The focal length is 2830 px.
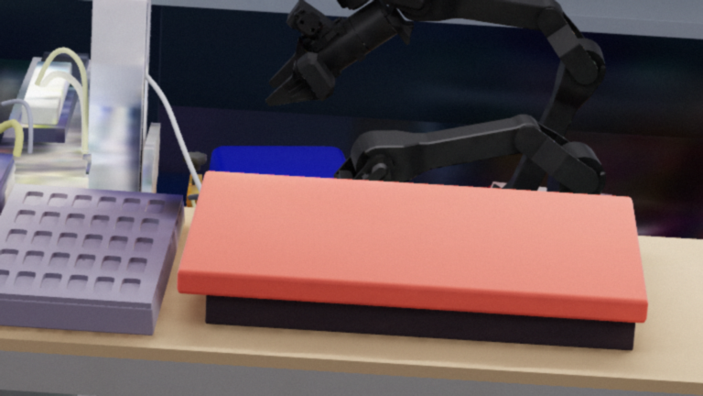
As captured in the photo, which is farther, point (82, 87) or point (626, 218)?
point (82, 87)

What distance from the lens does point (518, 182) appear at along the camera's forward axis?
13.129 feet

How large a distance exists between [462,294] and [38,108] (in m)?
1.007

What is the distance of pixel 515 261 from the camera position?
2720mm

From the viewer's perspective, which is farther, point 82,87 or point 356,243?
point 82,87

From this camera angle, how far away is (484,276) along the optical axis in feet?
8.790

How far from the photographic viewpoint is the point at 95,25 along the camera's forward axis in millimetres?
3417

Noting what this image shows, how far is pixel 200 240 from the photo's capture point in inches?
107.46

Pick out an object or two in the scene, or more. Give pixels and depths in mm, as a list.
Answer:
- red-orange lid (415, 258): 2715 mm

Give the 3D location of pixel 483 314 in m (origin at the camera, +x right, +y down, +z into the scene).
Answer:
(0.124, 0.110, 2.665)

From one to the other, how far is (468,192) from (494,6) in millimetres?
1052

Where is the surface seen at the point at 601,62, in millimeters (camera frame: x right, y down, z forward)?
(347, -187, 3930)

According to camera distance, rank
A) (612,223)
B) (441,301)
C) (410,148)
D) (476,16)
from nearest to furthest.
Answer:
(441,301) < (612,223) < (410,148) < (476,16)

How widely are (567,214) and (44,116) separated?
35.18 inches

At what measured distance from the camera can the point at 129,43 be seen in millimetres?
3425

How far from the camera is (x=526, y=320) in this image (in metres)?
2.665

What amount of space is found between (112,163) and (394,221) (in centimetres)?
75.0

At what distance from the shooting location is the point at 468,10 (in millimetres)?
3918
